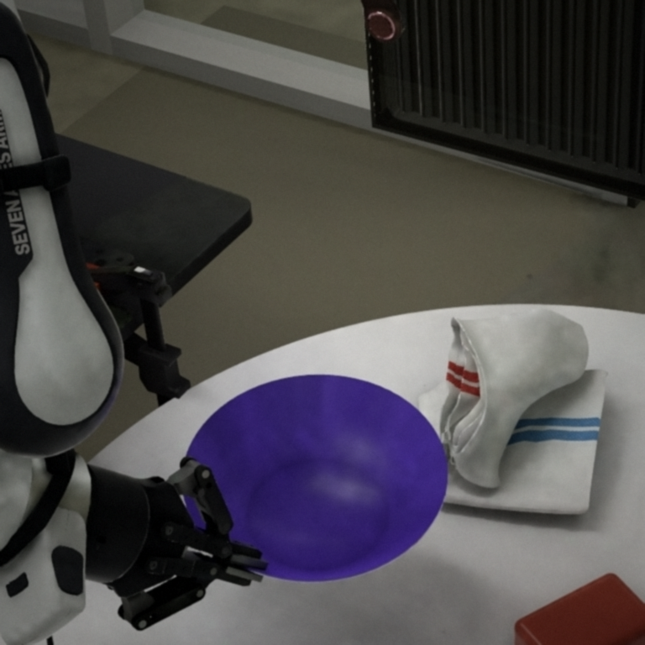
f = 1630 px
(1) How far is the white towel near (464, 411) from me, looking through this camera (meters)? Digits only.
Solution: 1.40
(2) Distance of the spot at (523, 285) from the lens (meters)? Digits only.
Solution: 2.81
(3) What distance is the purple dish near (305, 505) from the camera at (meters)? Digits only.
Solution: 1.27
(4) The spot at (107, 546) closer than the spot at (410, 384)? (yes/no)
Solution: yes
(5) Which one is more in the foreground, the spot at (467, 165) or the spot at (196, 485)?
Solution: spot at (196, 485)
